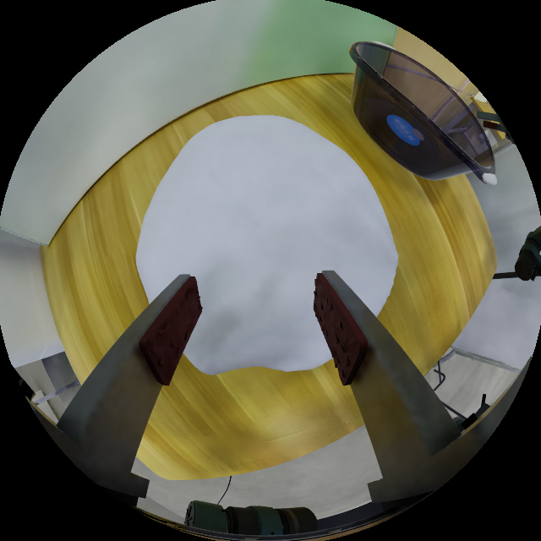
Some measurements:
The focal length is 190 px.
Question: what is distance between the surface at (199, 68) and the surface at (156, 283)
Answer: My estimate is 15.5 inches.

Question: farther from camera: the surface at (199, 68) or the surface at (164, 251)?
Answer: The surface at (199, 68) is further.

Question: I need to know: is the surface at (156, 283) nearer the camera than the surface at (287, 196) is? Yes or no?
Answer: yes

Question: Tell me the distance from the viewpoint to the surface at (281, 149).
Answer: Maybe 6.7 inches.

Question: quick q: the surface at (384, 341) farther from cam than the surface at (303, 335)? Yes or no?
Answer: no

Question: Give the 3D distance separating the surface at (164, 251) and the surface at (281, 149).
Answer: About 6.1 inches, straight-line.

